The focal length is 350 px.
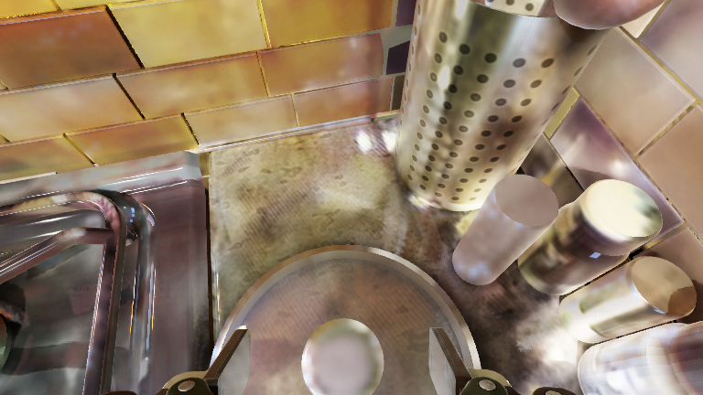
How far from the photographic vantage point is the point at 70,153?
0.32m

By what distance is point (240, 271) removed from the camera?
0.943ft

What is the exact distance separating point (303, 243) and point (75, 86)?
0.694 ft

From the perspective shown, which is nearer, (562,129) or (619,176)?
(619,176)

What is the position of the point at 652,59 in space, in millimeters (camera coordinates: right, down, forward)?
(170, -78, 200)

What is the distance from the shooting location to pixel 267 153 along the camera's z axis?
352 millimetres

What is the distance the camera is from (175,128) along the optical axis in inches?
12.76

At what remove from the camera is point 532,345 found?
0.26 meters

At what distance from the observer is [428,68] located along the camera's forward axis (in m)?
0.22

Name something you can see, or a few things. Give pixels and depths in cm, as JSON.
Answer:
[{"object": "stove grate", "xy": [118, 234], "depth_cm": 27.5}, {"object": "salt shaker", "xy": [477, 256], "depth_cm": 24.3}, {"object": "shiny jar", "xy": [550, 269], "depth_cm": 24.8}, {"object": "shiny shaker", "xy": [587, 317], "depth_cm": 23.5}, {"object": "spice jar", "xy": [632, 361], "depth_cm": 19.5}]

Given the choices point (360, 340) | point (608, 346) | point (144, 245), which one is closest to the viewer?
point (360, 340)

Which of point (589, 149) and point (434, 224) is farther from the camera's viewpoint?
point (434, 224)

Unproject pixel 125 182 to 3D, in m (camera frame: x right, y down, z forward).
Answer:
(-0.199, -0.013, 0.311)

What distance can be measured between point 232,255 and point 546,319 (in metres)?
0.25

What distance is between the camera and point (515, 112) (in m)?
0.21

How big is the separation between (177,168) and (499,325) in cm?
29.8

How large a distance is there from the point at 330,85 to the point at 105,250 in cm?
23.0

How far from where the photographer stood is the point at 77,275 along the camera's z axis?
293mm
